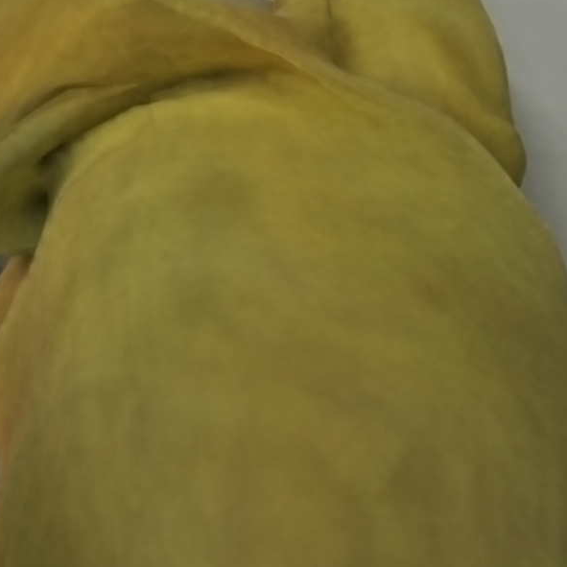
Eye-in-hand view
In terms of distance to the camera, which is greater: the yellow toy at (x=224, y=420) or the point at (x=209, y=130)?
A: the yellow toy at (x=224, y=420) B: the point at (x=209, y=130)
B: the point at (x=209, y=130)
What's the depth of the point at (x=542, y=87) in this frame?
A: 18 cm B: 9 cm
A: 18 cm
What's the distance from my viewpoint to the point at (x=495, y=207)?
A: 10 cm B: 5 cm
A: 10 cm
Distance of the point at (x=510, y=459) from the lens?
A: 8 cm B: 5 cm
A: 8 cm
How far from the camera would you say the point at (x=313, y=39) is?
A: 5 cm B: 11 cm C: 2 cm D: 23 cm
B: 11 cm
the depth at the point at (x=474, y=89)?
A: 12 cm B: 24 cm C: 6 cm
A: 12 cm
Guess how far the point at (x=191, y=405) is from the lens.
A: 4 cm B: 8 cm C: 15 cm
B: 8 cm
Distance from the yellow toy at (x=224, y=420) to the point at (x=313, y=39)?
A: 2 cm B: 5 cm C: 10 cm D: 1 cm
B: 5 cm
